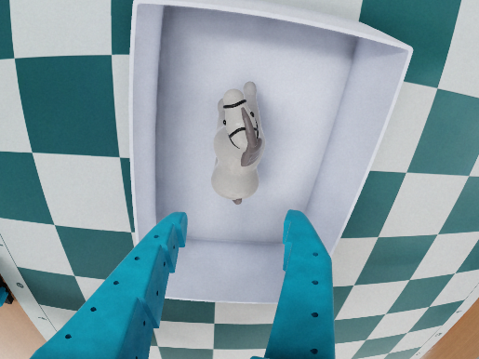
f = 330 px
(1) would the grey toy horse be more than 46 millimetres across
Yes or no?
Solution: No
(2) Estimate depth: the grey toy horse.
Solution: That's 133 millimetres.
